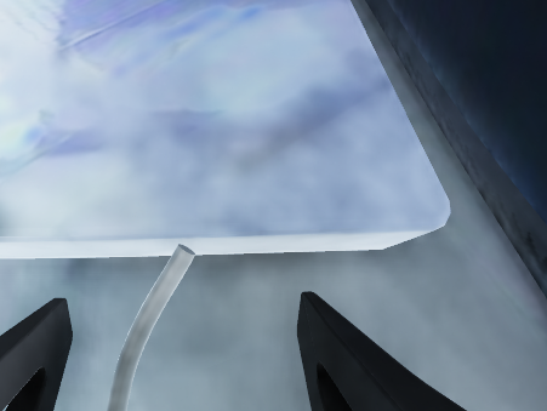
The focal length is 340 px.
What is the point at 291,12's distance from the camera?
0.109 meters

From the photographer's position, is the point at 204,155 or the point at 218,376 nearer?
the point at 204,155

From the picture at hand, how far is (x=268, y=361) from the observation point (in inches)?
4.49

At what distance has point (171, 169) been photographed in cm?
8.5

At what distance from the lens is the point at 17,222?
7.3 cm

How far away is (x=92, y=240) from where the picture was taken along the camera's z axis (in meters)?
0.079

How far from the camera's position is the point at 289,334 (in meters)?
0.118

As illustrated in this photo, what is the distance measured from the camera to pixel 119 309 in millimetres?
108

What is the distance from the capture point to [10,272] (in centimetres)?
10.2

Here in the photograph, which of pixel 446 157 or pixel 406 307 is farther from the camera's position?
pixel 446 157

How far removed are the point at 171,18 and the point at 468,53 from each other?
0.328 ft

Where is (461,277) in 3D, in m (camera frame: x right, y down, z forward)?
(0.060, 0.021, 0.136)

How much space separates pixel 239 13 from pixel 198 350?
0.110 meters

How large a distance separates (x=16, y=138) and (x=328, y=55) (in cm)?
9.7

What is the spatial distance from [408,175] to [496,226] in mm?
65

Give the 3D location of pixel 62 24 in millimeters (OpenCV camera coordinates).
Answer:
(-70, -60, 91)

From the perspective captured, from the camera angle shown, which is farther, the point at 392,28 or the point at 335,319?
the point at 392,28

